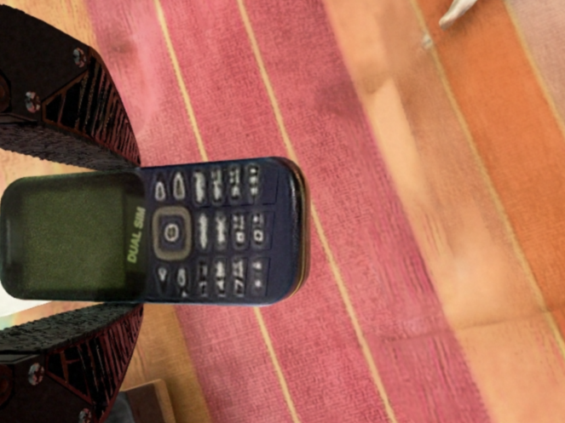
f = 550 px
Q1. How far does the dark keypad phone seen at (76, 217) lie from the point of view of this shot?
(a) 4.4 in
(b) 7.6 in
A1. b

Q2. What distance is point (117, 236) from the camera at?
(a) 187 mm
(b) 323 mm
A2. a

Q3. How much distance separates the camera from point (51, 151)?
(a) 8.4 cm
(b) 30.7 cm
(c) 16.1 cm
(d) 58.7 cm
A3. c

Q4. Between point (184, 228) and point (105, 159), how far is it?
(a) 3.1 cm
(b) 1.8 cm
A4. a

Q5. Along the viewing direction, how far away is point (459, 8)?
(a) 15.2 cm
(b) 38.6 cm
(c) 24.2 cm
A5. c

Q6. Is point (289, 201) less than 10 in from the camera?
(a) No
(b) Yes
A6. b

